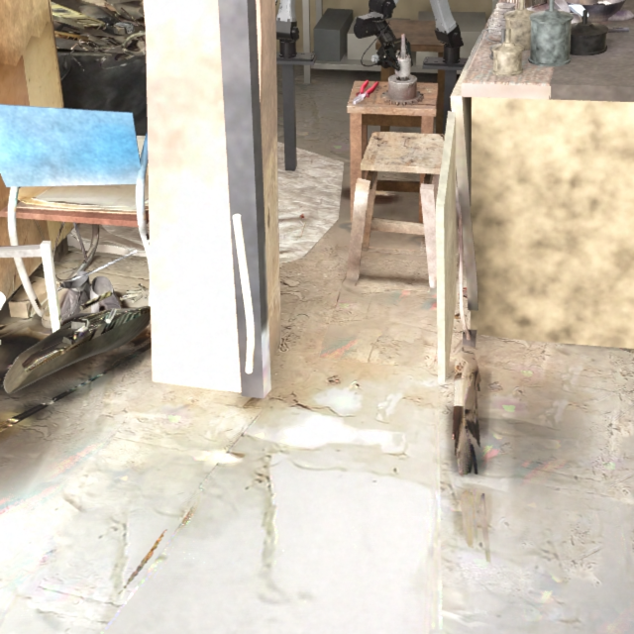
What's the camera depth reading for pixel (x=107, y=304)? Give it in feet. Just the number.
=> 13.3
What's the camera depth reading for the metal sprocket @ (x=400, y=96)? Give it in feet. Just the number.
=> 14.8
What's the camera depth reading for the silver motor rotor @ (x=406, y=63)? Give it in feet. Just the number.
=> 14.7
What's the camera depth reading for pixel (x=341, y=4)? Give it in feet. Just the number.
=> 20.9
